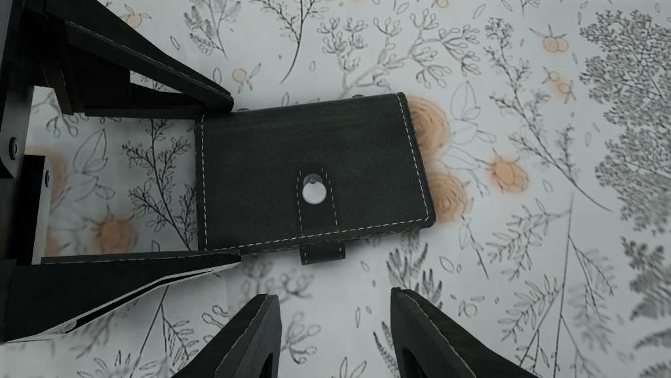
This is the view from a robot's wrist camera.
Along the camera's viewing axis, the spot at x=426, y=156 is 7.5 inches out.
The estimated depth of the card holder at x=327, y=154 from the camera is 6.6 inches.
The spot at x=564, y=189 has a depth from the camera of 7.4 inches.
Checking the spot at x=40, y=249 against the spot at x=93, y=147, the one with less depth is the spot at x=40, y=249.
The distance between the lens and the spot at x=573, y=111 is 7.9 inches.
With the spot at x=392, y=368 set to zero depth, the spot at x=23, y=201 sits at -1.0 inches.
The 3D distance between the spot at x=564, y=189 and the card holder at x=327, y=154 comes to 5.1 inches.
